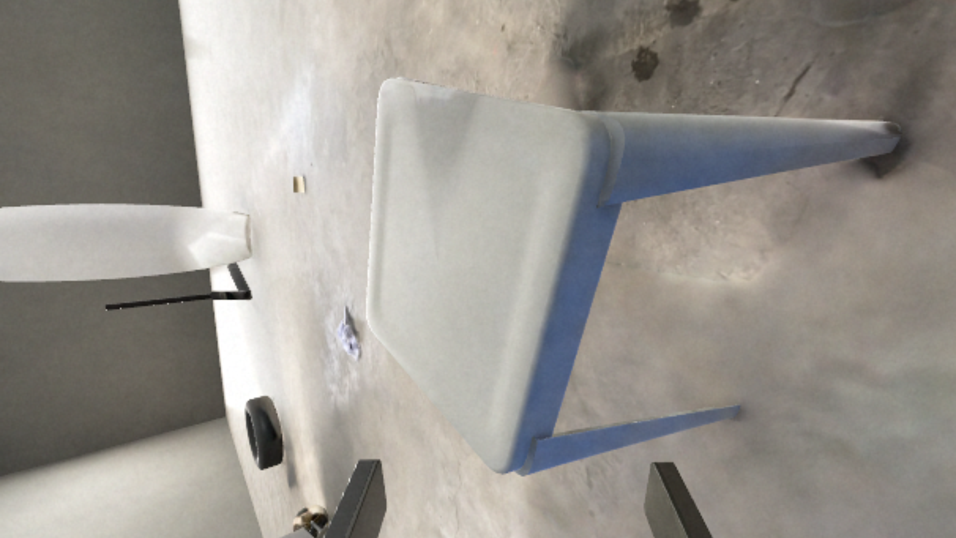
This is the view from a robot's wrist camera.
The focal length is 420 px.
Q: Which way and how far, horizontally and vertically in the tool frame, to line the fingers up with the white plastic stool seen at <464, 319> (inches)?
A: Left by 1.7 inches, down by 2.6 inches
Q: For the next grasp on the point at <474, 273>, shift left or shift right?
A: Left
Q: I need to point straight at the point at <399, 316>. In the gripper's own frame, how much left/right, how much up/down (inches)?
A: Left by 5.3 inches, down by 4.3 inches
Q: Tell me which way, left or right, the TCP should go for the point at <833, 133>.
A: Right
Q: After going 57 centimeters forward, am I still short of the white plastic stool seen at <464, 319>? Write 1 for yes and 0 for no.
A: 0
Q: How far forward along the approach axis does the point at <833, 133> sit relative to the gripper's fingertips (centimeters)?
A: 30.6 centimeters
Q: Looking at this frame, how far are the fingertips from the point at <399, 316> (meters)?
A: 0.403 meters
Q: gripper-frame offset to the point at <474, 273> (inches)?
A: Left by 1.3 inches, down by 0.7 inches, forward by 10.1 inches
